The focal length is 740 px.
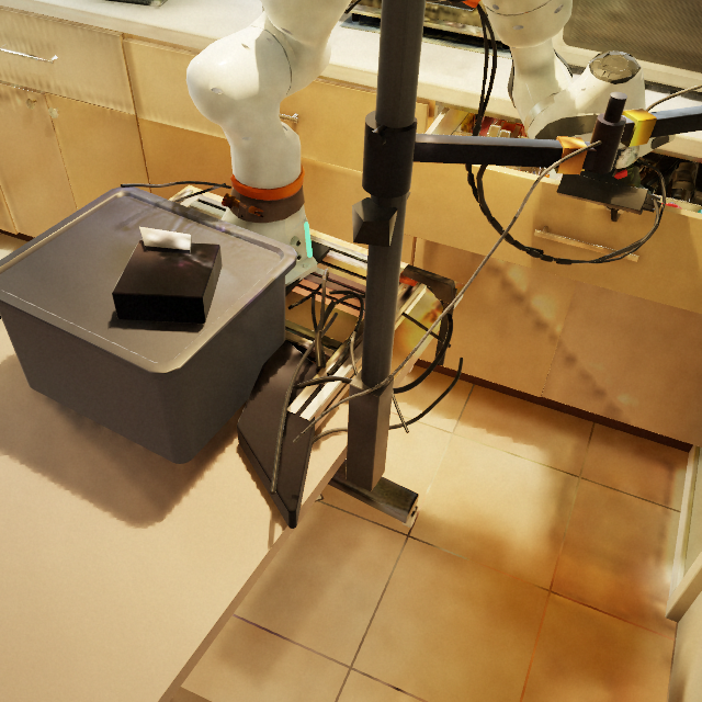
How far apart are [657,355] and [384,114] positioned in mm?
1320

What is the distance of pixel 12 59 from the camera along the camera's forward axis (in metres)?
1.993

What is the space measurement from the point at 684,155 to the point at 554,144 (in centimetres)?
88.0

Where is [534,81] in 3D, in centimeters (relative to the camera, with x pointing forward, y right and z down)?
(113.5, 28.3, -41.4)

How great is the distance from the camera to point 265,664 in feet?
5.279

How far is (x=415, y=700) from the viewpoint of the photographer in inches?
61.51

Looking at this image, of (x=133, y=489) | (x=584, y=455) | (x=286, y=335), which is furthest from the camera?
(x=584, y=455)

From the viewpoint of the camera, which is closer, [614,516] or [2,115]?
[614,516]

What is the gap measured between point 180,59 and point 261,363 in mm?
1019

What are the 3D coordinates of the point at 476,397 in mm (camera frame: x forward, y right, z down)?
(2174, 370, 137)

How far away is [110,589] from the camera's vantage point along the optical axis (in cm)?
88.4

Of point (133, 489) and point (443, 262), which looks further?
point (443, 262)

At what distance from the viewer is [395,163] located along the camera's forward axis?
2.320ft

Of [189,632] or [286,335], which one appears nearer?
[189,632]

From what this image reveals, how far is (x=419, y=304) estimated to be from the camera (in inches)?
50.61

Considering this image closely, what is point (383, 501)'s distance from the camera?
5.790ft

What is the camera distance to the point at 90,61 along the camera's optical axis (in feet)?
6.200

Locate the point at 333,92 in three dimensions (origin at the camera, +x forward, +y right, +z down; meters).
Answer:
(1.667, -0.038, -0.584)

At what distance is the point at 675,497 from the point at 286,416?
1338 millimetres

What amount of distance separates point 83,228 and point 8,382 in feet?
0.864

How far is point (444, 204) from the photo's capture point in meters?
1.502

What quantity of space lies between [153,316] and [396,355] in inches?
16.34

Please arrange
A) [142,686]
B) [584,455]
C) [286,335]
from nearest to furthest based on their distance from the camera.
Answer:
[142,686] < [286,335] < [584,455]
